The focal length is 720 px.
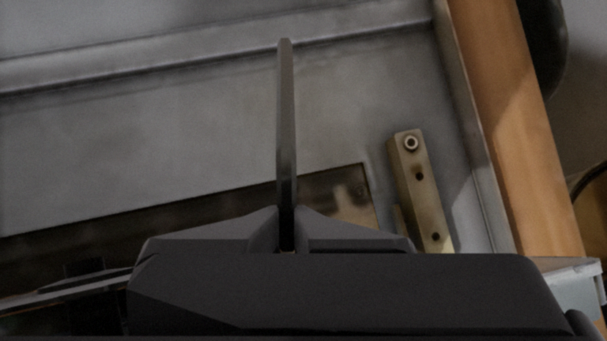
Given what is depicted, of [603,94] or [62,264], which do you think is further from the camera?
[603,94]

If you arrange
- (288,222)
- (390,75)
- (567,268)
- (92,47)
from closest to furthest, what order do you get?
(288,222), (567,268), (92,47), (390,75)

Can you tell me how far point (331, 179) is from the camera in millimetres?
476

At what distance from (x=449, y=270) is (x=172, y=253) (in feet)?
0.15

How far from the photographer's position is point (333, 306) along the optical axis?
4.52 inches

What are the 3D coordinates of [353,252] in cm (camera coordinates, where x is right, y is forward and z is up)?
(0.9, 12.5, -1.4)

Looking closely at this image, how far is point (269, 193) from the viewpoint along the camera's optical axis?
0.47 metres

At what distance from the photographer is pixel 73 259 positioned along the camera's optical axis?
0.44 meters

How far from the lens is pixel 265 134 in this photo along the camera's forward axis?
472mm

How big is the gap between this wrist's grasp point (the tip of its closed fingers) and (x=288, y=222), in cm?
1.2

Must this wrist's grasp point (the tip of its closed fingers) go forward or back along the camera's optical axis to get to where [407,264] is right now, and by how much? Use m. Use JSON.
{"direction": "back", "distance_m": 0.084}

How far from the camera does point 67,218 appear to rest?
44.0 centimetres

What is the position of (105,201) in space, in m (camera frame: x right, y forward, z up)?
(-0.123, 0.445, -0.019)

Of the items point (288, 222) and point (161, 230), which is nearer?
point (288, 222)

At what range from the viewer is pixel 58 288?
0.38 m

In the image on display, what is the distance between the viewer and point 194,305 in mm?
115

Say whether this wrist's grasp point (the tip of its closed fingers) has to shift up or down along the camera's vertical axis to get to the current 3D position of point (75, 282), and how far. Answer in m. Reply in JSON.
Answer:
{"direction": "down", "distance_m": 0.043}

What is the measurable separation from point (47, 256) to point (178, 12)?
178 mm

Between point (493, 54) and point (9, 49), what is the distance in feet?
1.08

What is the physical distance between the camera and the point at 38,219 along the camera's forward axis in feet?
1.43

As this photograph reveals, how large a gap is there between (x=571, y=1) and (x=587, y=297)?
1104 millimetres

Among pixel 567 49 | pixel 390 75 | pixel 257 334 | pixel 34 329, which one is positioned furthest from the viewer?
pixel 567 49

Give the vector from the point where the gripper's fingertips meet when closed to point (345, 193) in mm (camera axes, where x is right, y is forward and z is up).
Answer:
(33, 271, 0)

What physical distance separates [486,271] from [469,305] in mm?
10

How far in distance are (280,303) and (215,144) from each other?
0.35m

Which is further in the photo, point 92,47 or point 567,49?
point 567,49

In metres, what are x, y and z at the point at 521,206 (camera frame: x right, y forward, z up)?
(0.152, 0.499, -0.025)
